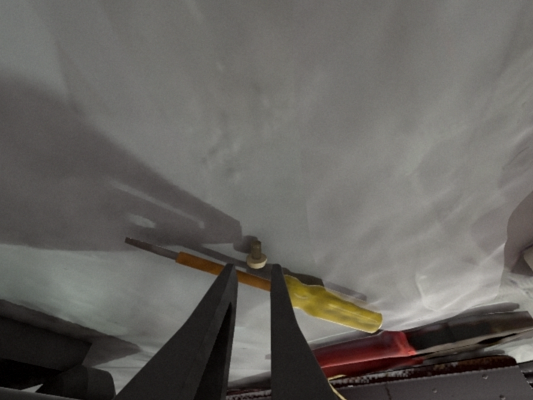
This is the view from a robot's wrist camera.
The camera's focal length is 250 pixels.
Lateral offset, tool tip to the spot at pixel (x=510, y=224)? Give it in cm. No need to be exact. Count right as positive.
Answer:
11
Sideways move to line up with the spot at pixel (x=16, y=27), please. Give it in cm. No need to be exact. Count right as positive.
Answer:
-6
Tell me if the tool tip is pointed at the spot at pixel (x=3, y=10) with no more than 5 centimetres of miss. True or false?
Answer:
False.
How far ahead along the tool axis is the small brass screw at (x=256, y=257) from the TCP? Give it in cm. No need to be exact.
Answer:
1
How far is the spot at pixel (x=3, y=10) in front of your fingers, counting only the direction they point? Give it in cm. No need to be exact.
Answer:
2
